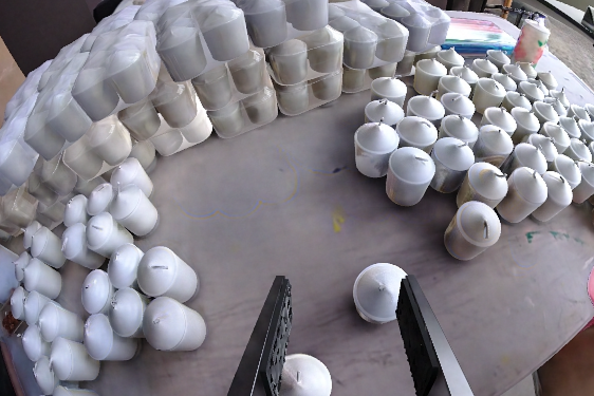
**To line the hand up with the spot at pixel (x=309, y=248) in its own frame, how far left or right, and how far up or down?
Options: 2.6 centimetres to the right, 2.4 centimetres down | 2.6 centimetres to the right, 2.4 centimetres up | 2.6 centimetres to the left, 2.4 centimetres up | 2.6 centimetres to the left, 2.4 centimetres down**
2.6 centimetres to the left, 2.4 centimetres down

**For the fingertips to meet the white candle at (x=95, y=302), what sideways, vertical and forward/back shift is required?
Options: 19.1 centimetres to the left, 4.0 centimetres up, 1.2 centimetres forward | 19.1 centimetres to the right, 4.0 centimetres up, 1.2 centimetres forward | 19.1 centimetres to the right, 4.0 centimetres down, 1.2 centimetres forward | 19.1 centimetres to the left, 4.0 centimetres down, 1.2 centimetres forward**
19.1 centimetres to the left, 4.0 centimetres down, 1.2 centimetres forward

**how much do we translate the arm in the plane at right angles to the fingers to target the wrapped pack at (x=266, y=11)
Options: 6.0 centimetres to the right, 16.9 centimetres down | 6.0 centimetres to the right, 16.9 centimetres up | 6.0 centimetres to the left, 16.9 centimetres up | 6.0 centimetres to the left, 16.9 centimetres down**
6.0 centimetres to the left, 16.9 centimetres up

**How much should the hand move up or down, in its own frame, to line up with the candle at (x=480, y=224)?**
1.0 centimetres up

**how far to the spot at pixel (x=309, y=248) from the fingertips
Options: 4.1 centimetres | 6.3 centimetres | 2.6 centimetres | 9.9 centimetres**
9.9 centimetres

